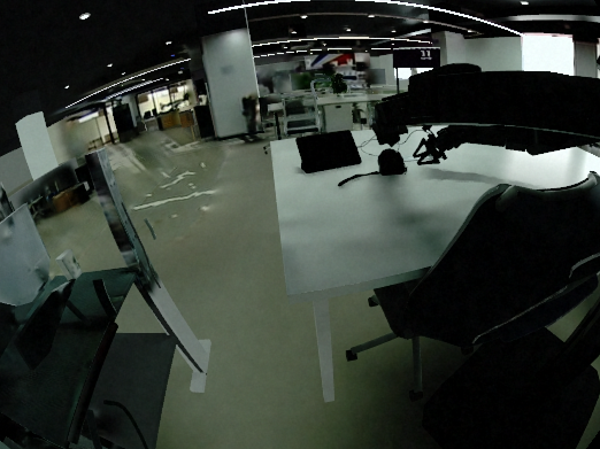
Now find how far the black tablet at pixel (310,147) is from the black tape measure at pixel (391,163). [mm] Leave out the unit.
302
How far is the black tape measure at pixel (391,163) from where the picture was taken (mm)? Leave out the unit.
824
The black tablet at pixel (310,147) is how far from the camera (mm)? Leave out the unit.
941
